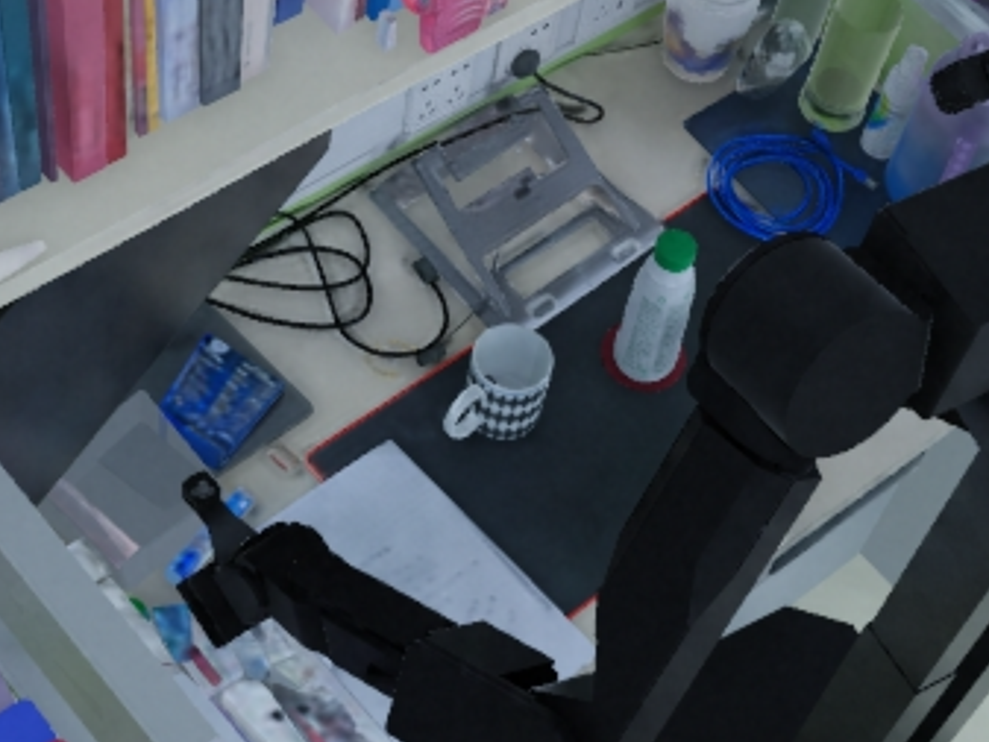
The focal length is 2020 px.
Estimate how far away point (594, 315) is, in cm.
209.6
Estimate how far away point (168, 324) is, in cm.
179.2
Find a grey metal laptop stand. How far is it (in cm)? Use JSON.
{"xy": [485, 233], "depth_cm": 207.7}
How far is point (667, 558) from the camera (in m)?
1.409
